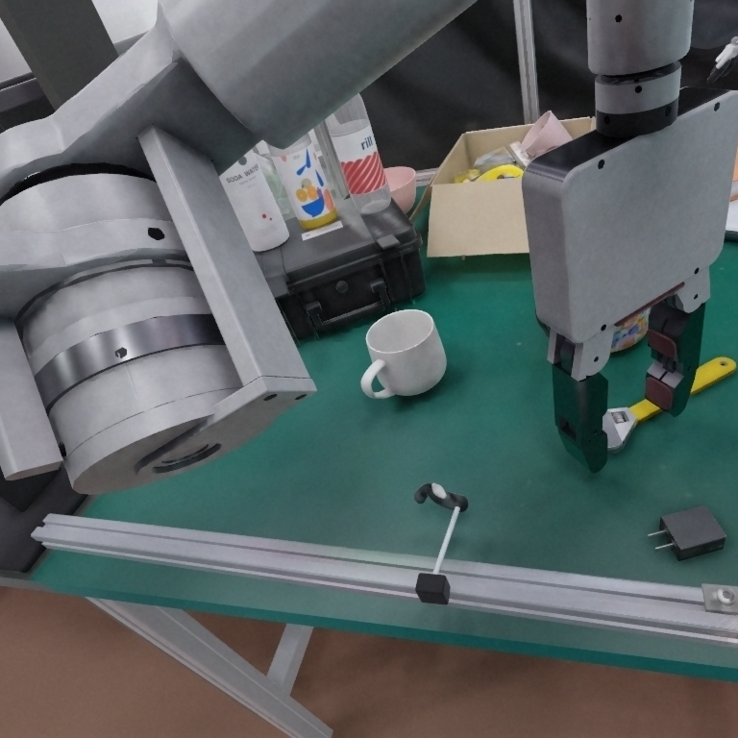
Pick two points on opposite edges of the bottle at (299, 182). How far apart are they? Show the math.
Real size ≈ 6.5 cm
Edges: (284, 189), (323, 173)
Size in pixels = √((323 − 284)² + (189 − 173)²) = 42 px
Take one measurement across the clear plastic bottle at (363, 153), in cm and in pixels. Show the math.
Real size ≈ 5.9 cm
Edges: (340, 161), (377, 149)
Size in pixels = √((377 − 340)² + (161 − 149)²) = 39 px
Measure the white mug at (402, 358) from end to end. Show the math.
Real size ≈ 11.2 cm
Edges: (397, 311), (406, 395)
Size in pixels = √((406 − 397)² + (395 − 311)²) = 84 px
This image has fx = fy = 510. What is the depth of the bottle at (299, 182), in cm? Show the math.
Distance from the camera = focal length × real size / size in pixels = 510 × 6.5 / 42 = 78.9 cm
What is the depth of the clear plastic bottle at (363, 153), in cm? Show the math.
Distance from the camera = focal length × real size / size in pixels = 510 × 5.9 / 39 = 77.2 cm
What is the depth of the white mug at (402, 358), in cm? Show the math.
Distance from the camera = focal length × real size / size in pixels = 510 × 11.2 / 84 = 68.0 cm
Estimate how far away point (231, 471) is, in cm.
62.9
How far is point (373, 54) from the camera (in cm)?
20.5
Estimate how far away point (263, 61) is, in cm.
19.4
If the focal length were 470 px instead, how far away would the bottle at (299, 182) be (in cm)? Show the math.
Distance from the camera = focal length × real size / size in pixels = 470 × 6.5 / 42 = 72.7 cm
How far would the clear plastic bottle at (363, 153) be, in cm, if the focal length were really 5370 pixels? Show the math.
Distance from the camera = focal length × real size / size in pixels = 5370 × 5.9 / 39 = 812.4 cm
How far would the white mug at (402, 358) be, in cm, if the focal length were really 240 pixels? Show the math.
Distance from the camera = focal length × real size / size in pixels = 240 × 11.2 / 84 = 32.0 cm
